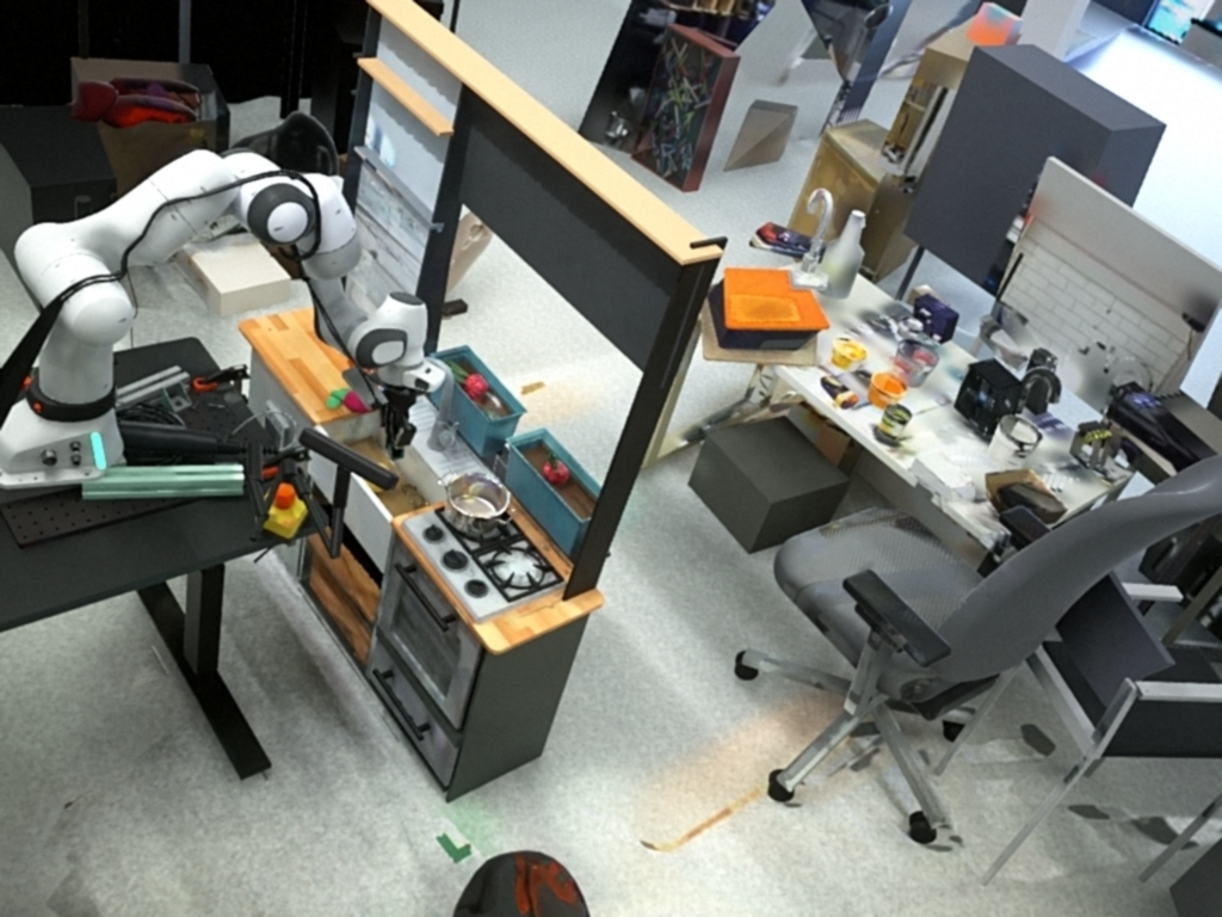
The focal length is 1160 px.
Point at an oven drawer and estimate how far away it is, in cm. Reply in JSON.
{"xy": [413, 722], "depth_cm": 247.5}
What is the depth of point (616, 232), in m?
2.004
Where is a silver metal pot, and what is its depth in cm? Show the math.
Pixel: (483, 510)
Endpoints: (464, 472), (489, 532)
Apparent size = √((489 − 464)² + (532 − 472)²) = 65 px
True size ≈ 13.7 cm
Depth = focal length × true size / apparent size = 1160 × 13.7 / 65 = 244.5 cm
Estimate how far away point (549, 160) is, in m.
2.097
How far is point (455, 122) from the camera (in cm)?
224.4
